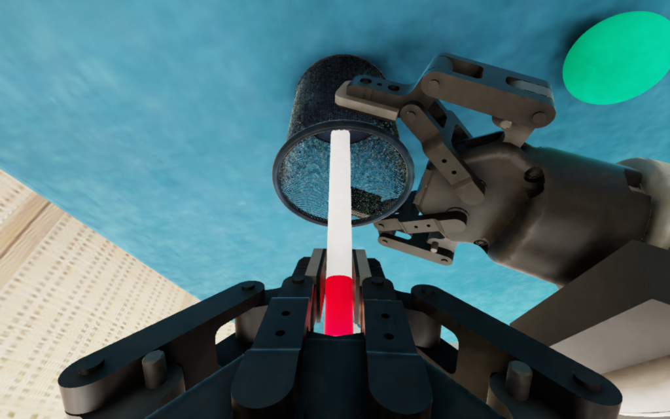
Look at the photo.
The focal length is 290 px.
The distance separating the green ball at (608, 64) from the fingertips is 8.1 in.
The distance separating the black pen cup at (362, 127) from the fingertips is 3.0 in.
